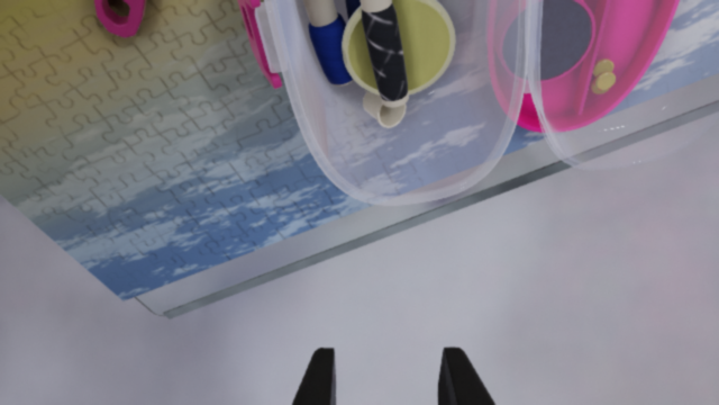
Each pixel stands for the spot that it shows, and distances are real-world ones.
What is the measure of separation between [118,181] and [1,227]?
13.93 inches

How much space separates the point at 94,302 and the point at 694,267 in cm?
37.9

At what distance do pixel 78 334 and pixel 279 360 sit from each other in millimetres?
176

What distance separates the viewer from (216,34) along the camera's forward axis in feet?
0.86

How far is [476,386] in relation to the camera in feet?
0.31

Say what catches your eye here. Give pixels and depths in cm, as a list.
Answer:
- pink thread snips (129, 26): 24.8 cm
- black thread spool (382, 57): 24.1 cm
- blue thread spool (331, 57): 25.5 cm

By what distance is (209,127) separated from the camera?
295 mm

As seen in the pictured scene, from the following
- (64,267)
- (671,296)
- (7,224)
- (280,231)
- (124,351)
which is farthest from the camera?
(7,224)

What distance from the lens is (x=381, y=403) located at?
28.6 centimetres

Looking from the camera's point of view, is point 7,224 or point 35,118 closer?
point 35,118

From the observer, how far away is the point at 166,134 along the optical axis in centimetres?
29.5

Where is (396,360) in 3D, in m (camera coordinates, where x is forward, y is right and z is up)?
(0.299, 0.018, -0.077)

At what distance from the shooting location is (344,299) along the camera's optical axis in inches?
13.37

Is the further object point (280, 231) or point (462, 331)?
point (280, 231)

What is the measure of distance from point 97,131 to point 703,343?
280 mm

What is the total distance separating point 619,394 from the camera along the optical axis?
24.4 centimetres

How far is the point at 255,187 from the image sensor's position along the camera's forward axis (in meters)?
0.32

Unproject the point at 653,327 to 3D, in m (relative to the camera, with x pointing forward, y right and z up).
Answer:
(0.256, 0.123, -0.052)
